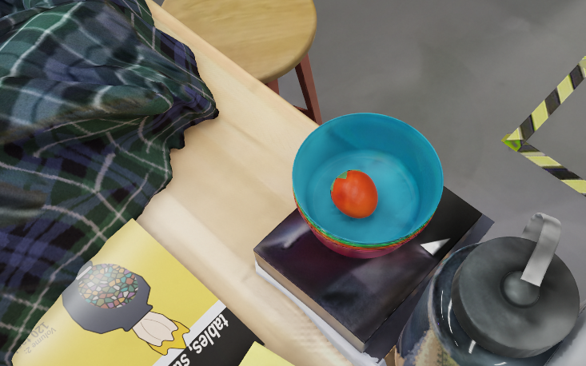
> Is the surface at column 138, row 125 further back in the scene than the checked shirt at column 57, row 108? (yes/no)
Yes.
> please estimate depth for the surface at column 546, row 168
Approximately 1.771 meters.
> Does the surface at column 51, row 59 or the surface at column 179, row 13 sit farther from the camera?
The surface at column 179, row 13.
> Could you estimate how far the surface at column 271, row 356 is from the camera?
Approximately 0.477 meters.
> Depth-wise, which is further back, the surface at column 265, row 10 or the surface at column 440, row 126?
The surface at column 440, row 126.
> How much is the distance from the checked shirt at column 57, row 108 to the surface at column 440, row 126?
Approximately 1.540 meters.
